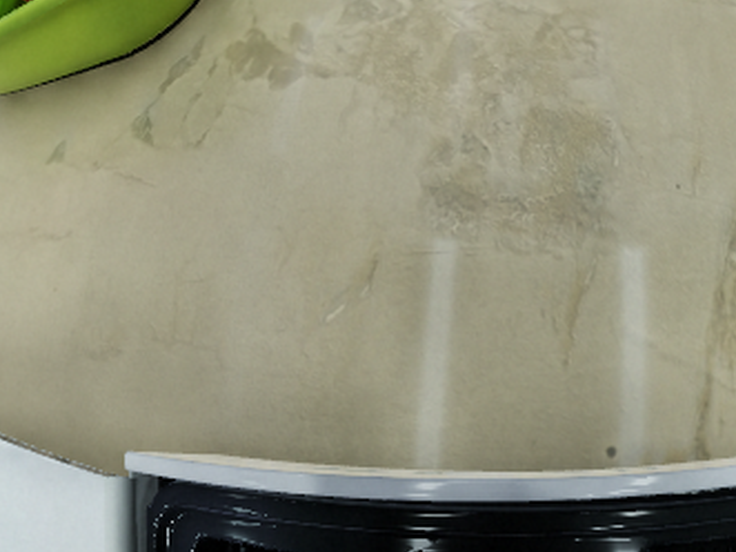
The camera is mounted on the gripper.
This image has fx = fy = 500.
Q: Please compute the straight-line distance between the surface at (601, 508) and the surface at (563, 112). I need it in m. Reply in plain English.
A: The vector from the surface at (601, 508) to the surface at (563, 112) has a length of 0.17 metres.
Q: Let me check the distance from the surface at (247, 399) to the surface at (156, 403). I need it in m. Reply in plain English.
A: Going straight from the surface at (247, 399) to the surface at (156, 403) covers 0.05 metres.
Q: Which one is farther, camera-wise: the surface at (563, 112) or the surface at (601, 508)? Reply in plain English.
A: Of the surface at (563, 112) and the surface at (601, 508), the camera is farther from the surface at (563, 112).
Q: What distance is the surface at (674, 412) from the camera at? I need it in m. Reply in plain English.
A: Relative to the camera, the surface at (674, 412) sits at a depth of 0.15 metres.
